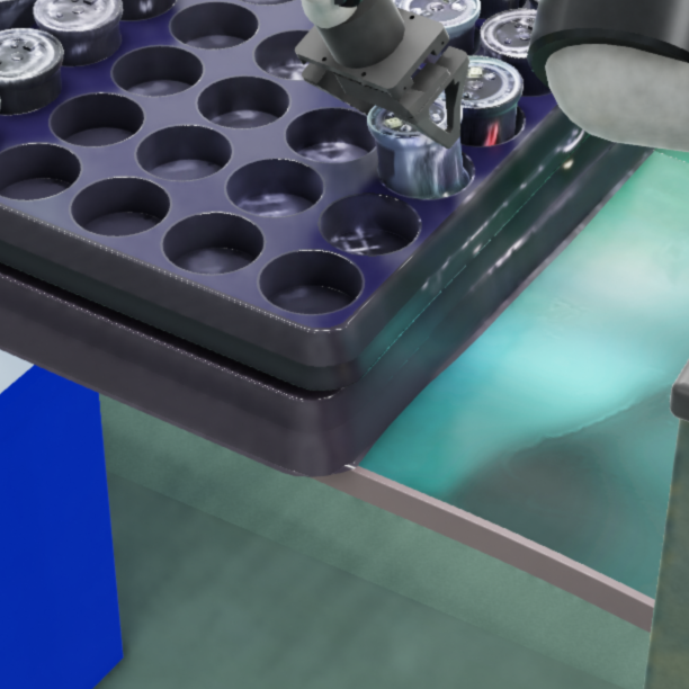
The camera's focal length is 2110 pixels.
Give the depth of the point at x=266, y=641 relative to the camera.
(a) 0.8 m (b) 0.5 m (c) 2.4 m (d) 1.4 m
c
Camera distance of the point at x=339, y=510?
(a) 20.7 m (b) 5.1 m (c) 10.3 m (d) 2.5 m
d
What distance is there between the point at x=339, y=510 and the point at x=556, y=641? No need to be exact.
0.3 m.
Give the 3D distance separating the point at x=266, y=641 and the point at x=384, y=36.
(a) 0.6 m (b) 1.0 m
b
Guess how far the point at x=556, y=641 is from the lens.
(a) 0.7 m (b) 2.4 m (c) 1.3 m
b
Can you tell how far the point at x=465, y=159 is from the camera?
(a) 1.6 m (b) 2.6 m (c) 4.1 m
a
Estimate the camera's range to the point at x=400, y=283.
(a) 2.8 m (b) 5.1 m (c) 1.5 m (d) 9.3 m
c
